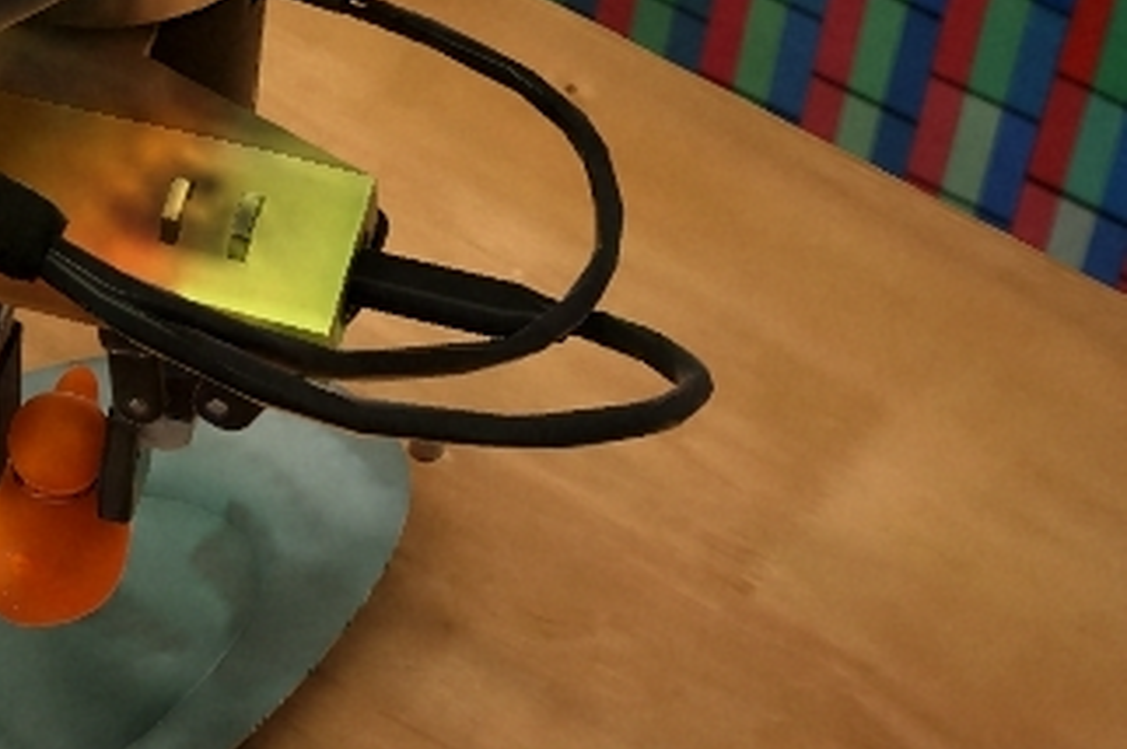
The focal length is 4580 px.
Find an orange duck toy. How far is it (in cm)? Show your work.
Location: (36, 540)
Edges: (14, 413), (65, 622)
Span in the image = √((65 − 14)² + (622 − 413)²) = 215 px
Actual span ≈ 5.0 cm
Depth = focal length × actual span ÷ span in the image = 4580 × 5.0 ÷ 215 = 106.5 cm
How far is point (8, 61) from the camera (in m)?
0.877
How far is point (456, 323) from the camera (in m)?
0.849
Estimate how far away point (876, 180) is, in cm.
120.1
